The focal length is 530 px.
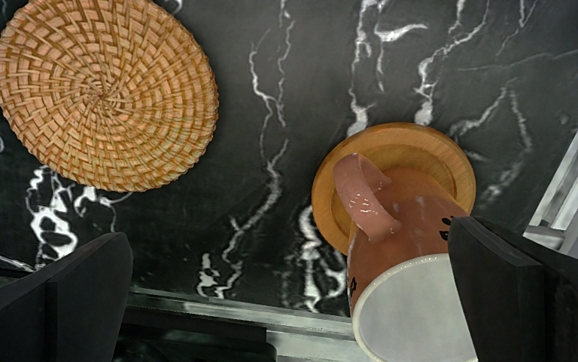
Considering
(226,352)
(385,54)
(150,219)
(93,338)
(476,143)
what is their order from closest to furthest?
1. (93,338)
2. (385,54)
3. (476,143)
4. (150,219)
5. (226,352)

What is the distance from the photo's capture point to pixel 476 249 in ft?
0.417

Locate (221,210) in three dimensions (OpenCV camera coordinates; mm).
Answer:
(-39, 17, 305)

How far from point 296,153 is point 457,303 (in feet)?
0.365

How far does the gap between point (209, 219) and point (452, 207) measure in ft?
0.458

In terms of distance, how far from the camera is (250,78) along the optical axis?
26.4 cm

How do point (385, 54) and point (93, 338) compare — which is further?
point (385, 54)

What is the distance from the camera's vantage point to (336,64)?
10.25 inches

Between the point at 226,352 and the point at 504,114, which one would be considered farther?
the point at 226,352

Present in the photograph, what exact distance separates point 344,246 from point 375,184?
62 mm

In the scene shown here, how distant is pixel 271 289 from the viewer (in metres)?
0.337

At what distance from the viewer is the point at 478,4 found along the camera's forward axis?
9.69 inches

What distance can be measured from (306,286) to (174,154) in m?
0.122

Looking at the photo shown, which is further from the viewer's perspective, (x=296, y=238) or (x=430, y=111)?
(x=296, y=238)

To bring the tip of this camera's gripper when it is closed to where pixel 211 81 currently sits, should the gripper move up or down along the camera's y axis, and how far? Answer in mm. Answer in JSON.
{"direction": "up", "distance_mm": 57}

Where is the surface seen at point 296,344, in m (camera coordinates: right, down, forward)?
(0.006, 0.114, 0.370)

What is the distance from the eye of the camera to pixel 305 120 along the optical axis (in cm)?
27.6

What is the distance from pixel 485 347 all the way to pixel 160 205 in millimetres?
214

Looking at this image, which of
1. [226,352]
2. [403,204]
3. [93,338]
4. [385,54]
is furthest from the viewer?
[226,352]

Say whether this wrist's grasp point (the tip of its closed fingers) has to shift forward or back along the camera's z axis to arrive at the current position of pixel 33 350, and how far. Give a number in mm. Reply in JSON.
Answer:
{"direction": "back", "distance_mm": 40}

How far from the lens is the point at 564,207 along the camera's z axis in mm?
326

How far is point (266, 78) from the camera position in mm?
264

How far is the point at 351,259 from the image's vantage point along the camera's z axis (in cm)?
23.8

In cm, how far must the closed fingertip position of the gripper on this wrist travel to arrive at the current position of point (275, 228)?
16.9

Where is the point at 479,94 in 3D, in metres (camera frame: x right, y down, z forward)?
(0.096, -0.044, 0.269)

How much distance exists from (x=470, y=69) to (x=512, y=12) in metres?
0.031

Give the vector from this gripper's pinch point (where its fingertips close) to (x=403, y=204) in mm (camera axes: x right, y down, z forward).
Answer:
(52, 3, 93)
